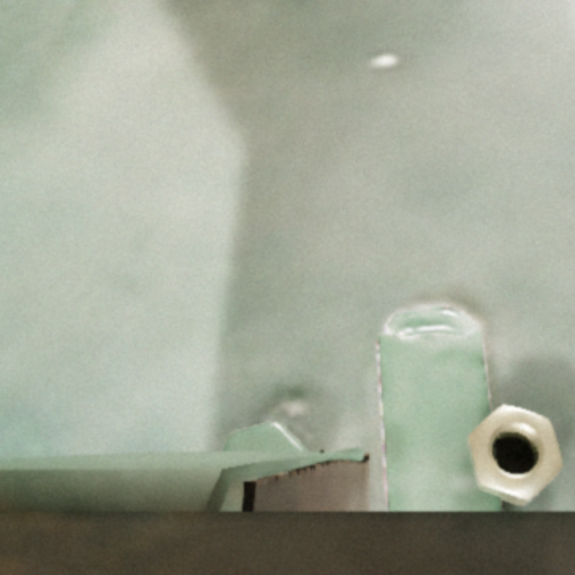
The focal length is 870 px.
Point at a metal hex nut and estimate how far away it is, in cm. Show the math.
Pixel: (529, 426)
Edges: (478, 487), (549, 421)
Span in the image = sqrt((549 - 478)^2 + (487 - 421)^2) = 97 px
Actual span: about 1.7 cm
Distance = focal length * actual span / span in the image = 870 * 1.7 / 97 = 15.2 cm
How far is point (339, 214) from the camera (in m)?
0.184
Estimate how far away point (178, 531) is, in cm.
2.2
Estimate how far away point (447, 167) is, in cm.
19.0
